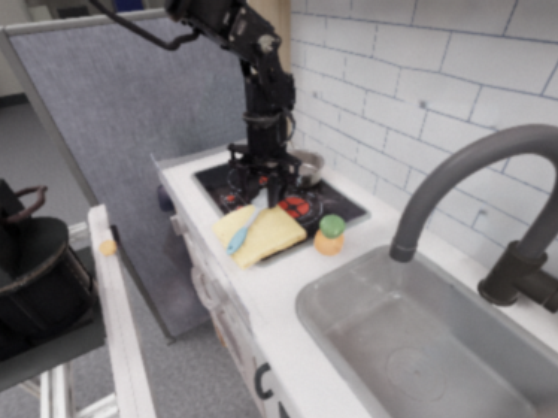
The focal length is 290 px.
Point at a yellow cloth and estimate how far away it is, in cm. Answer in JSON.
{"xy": [273, 226], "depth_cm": 40.5}
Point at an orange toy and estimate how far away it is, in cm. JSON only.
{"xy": [331, 247], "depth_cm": 36.8}
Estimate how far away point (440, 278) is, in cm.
34.4
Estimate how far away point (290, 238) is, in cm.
38.2
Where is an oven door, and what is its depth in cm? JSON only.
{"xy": [196, 273], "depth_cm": 56.8}
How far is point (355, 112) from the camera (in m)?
0.44
